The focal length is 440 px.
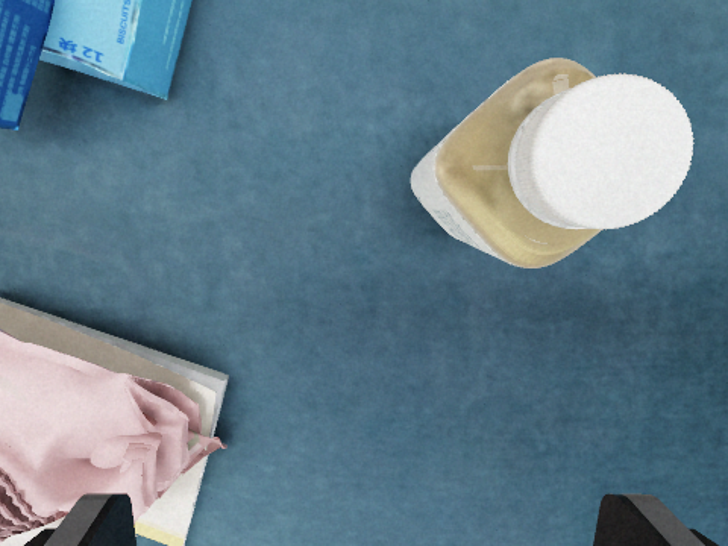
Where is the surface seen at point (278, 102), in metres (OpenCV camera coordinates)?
(-0.055, -0.109, 0.278)

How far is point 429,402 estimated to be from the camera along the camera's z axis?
1.003 feet

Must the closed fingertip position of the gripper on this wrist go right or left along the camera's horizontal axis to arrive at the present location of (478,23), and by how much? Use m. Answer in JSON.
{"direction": "right", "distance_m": 0.068}

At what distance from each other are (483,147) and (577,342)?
0.20 m

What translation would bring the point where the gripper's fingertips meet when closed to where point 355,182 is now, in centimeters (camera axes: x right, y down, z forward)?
(-0.6, -10.5, 19.7)

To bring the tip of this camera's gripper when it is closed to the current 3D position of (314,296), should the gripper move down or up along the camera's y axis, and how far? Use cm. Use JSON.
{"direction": "up", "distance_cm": 3.1}

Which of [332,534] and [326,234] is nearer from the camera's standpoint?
[326,234]

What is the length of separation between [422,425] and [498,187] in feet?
0.70

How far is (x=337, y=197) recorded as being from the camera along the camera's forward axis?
28.6 centimetres

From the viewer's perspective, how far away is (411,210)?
28.7 cm

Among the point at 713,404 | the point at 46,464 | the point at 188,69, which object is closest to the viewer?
the point at 46,464

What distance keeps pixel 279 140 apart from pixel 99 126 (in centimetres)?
12.3

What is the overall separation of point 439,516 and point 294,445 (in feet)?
0.37

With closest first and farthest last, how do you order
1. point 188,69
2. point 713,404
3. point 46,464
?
1. point 46,464
2. point 188,69
3. point 713,404

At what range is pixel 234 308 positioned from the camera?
0.30 metres

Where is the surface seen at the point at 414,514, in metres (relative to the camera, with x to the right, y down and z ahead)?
(0.035, 0.172, 0.319)

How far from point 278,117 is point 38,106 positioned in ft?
0.54

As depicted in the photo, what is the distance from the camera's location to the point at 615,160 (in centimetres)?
11.0

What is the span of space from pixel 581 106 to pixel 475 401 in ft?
0.77

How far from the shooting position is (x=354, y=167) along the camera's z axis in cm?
28.3

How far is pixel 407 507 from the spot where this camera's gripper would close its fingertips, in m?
0.26

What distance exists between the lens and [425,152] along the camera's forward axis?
0.28 m

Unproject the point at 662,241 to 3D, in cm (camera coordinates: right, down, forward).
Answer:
(18.1, -1.9, 28.6)

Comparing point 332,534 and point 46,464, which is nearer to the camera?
point 46,464

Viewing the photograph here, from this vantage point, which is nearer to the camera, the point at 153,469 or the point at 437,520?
the point at 153,469

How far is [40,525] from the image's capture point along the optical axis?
0.21 meters

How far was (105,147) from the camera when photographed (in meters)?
0.28
